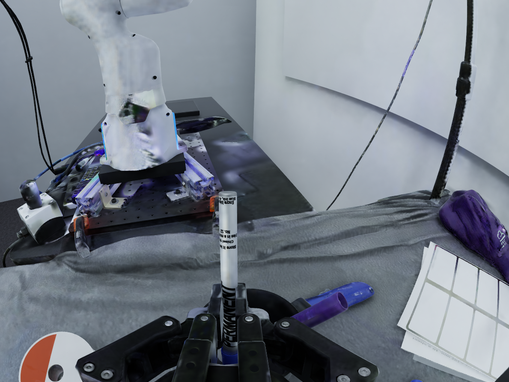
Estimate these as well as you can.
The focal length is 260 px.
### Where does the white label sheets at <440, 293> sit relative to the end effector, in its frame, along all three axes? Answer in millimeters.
304 millimetres right, 92 millimetres down, 97 millimetres forward

